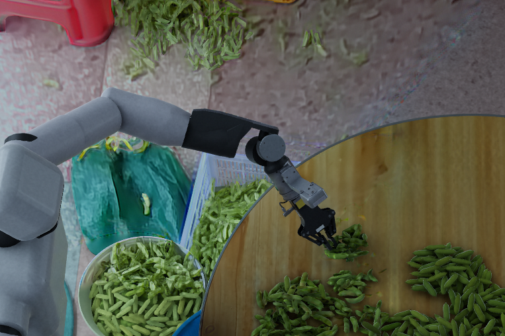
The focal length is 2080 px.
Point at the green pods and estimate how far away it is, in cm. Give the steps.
Position in the image: (153, 308)
Endpoints: (91, 304), (201, 282)
Size in the image = √((201 − 91)² + (304 − 282)²) = 112 px
Physical size ≈ 27.3 cm
Depth = focal length × physical size ÷ size in the image = 2080 × 27.3 ÷ 112 = 507.0 cm
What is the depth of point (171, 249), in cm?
500.3
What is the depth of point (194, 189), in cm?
534.0
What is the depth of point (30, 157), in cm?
390.1
